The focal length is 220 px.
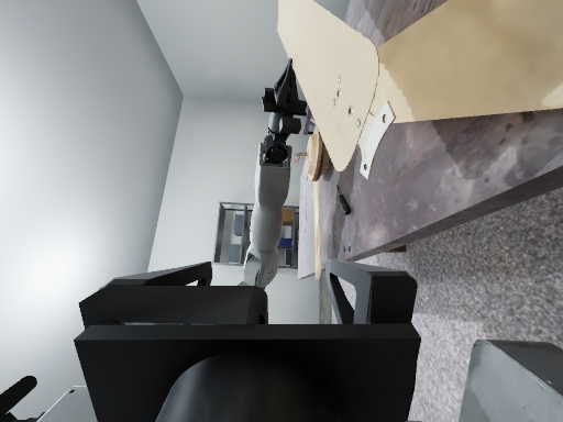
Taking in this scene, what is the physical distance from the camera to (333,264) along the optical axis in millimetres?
146

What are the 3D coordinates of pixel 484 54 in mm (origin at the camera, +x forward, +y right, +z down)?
(197, 183, -141)

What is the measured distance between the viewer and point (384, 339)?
0.064 m

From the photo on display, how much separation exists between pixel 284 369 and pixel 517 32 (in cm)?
28.3

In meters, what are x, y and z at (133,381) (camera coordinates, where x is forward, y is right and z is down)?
(0.068, -0.046, 0.053)

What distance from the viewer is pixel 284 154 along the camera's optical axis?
1.982 feet

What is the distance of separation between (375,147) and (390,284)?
139mm

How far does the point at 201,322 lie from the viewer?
0.073 m

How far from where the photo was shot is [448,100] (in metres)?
0.235

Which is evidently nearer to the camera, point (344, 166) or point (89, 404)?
point (344, 166)

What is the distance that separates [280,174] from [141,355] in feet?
1.873

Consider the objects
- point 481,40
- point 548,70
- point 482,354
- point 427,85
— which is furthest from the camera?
point 482,354

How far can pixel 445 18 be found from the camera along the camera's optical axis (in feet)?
0.780

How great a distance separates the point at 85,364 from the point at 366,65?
0.251m

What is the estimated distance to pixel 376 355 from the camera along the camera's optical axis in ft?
0.216

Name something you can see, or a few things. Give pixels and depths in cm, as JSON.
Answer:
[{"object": "beige fan blade", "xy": [343, 71], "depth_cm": 24.0}]

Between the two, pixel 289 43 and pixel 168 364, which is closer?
pixel 168 364

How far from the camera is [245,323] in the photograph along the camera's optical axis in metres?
0.070
